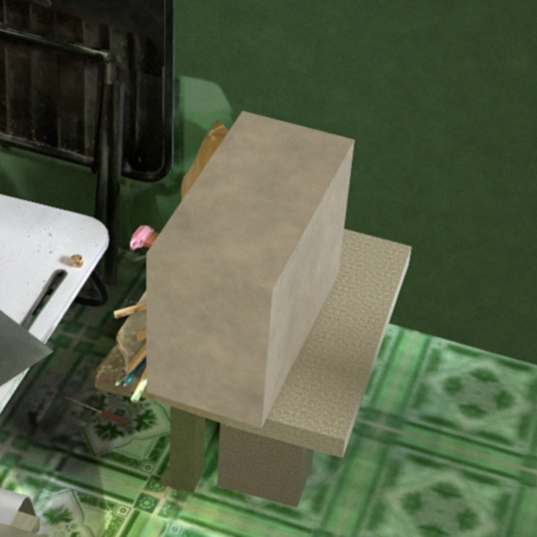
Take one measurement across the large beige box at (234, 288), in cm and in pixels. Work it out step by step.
Real size: about 49.9 cm
Endpoints: (197, 407), (286, 122)
Apparent size = sqrt((286 - 197)^2 + (407 - 122)^2) = 299 px
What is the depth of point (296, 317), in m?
2.25
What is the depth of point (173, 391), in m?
2.24
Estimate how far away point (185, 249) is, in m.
2.08
